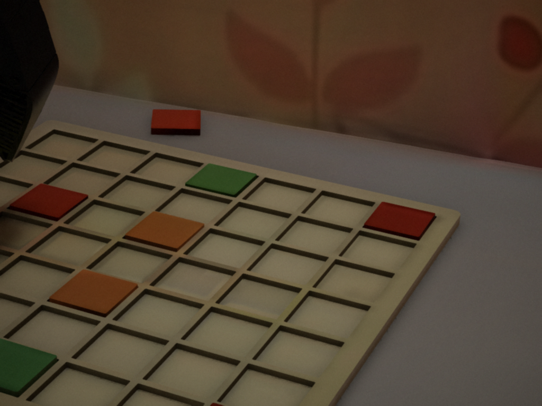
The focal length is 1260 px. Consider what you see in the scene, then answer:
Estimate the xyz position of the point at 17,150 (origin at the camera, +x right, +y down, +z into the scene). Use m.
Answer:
(-0.108, -0.022, 0.539)

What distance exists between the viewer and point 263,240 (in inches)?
21.19

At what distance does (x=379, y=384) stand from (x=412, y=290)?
0.067 meters

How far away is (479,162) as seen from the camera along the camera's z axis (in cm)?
63.2

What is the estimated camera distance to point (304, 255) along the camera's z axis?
1.746 feet

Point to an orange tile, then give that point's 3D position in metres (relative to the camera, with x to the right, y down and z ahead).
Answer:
(160, 235), at (-0.047, 0.014, 0.536)

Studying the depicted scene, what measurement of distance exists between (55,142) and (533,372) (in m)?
0.275

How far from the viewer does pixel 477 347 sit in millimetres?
480

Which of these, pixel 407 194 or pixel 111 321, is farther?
pixel 407 194

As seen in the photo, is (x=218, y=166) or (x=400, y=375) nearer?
(x=400, y=375)

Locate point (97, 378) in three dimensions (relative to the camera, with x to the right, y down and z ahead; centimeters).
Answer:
(-6.1, 6.2, 44.7)

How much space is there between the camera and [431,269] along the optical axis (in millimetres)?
532

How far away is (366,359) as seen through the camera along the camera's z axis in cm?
46.8

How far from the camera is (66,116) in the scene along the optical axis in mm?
663

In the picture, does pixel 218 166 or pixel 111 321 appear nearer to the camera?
pixel 111 321

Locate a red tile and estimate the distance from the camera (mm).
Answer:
(400,224), 554 mm

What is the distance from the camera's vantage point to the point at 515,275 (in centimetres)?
53.1

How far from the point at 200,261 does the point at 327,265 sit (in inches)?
2.05
